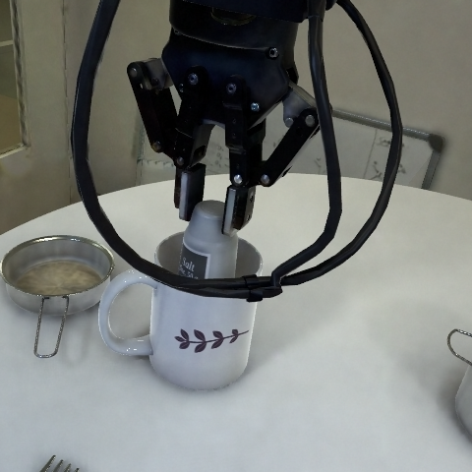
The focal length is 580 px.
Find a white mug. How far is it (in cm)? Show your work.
Position in the image: (190, 349)
Edge pixels: (98, 311), (248, 352)
Apparent size = √((248 − 98)² + (352 − 311)²) = 156 px
True size ≈ 11.9 cm
Depth = focal length × true size ÷ apparent size = 580 × 11.9 ÷ 156 = 44.2 cm
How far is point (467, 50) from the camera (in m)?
1.359
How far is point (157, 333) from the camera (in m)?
0.434
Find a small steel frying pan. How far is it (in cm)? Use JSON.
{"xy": [84, 278], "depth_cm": 54.7}
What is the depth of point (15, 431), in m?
0.392
